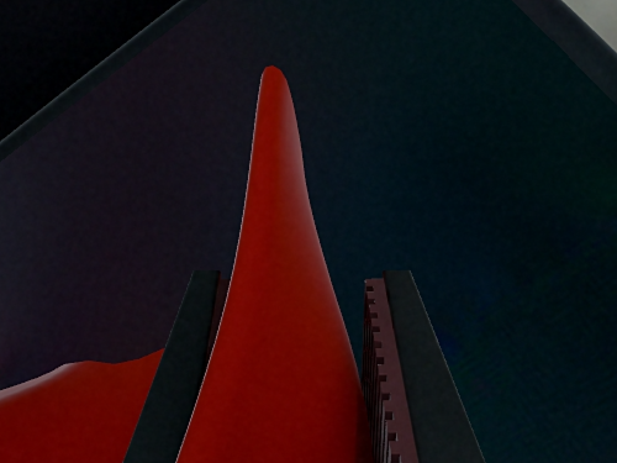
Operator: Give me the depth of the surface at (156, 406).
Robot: approx. 11 centimetres
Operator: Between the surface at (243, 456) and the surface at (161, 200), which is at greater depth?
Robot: the surface at (161, 200)
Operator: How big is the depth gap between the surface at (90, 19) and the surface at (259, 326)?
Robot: approx. 47 centimetres
